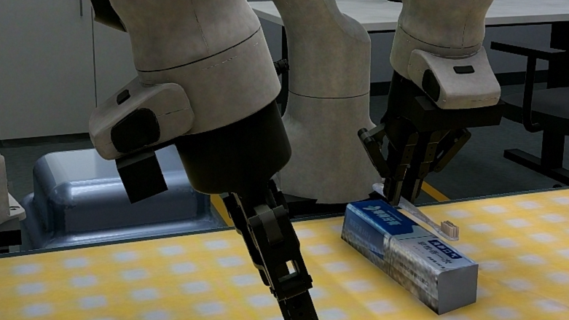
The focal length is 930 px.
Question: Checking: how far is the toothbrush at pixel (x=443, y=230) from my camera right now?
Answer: Roughly 96.3 centimetres.

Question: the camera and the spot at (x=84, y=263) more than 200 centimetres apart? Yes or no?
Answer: No

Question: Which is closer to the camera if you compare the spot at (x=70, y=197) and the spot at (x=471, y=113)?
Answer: I'd say the spot at (x=471, y=113).

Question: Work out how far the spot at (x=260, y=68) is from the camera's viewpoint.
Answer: It's 60.5 centimetres away.

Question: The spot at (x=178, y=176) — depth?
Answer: Depth: 130.9 centimetres.

